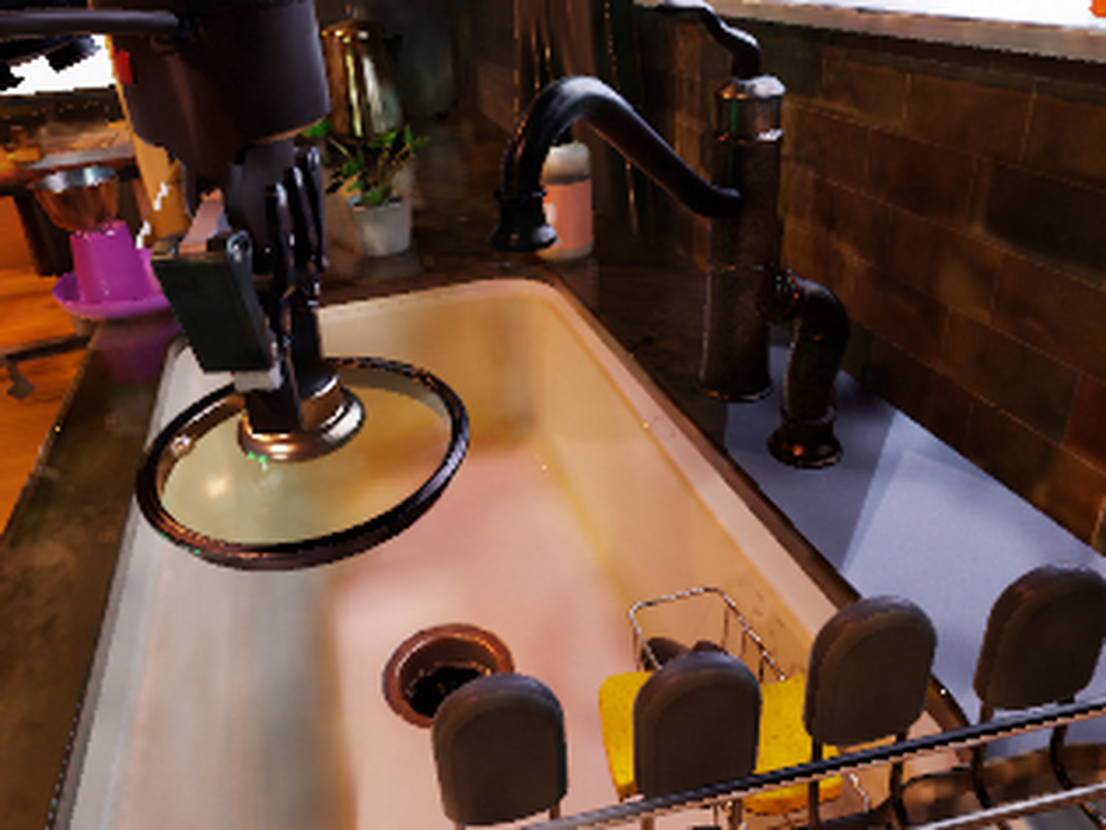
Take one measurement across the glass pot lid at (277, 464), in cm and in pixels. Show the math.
True size ~ 15.2 cm
Opposite edges: (140, 464), (462, 464)
Size in the image = 462 - 140 = 322 px
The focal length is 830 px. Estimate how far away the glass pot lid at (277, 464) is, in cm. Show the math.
Distance from the camera = focal length * true size / size in the image = 830 * 15.2 / 322 = 39.2 cm
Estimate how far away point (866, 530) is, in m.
0.494
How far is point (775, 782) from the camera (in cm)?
22.9
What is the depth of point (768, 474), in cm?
55.2
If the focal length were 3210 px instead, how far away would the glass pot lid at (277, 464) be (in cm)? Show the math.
Distance from the camera = focal length * true size / size in the image = 3210 * 15.2 / 322 = 151.5 cm
